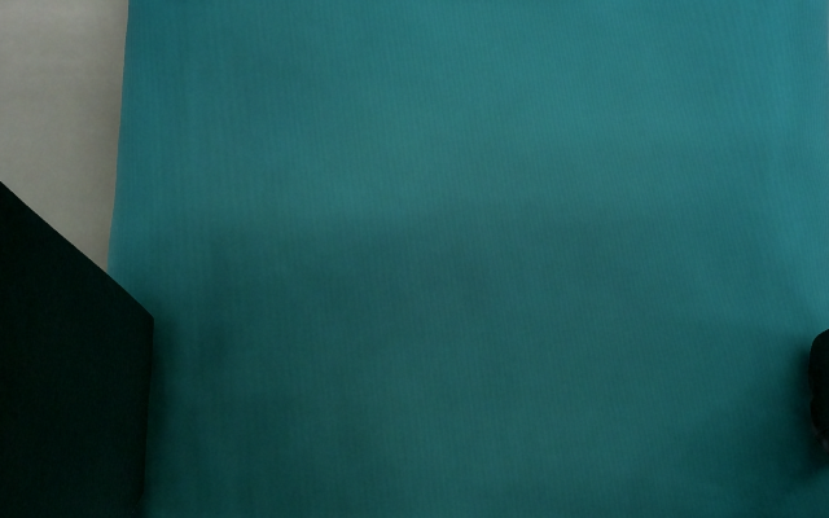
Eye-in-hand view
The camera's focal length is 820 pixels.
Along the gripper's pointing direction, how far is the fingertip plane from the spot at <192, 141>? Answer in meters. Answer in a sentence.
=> Along the tool axis, the spot at <192, 141> sits beyond the tool tip by 0.009 meters.
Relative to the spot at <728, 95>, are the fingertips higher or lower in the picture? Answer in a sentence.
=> The fingertips are lower in the picture.
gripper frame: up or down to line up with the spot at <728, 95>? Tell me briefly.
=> You'd move up.
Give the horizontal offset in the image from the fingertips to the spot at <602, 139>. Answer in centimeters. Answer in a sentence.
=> The left/right displacement of the spot at <602, 139> relative to the tool tip is 1.7 centimeters right.
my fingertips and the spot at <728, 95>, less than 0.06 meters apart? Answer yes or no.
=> yes
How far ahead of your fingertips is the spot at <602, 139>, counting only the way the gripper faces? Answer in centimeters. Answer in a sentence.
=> Only counting the approach direction, the spot at <602, 139> is forward of the fingertip plane by 1.3 centimeters.
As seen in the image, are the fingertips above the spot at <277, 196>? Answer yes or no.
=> No.
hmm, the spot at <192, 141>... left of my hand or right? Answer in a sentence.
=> Relative to the gripper, the spot at <192, 141> is on the left.
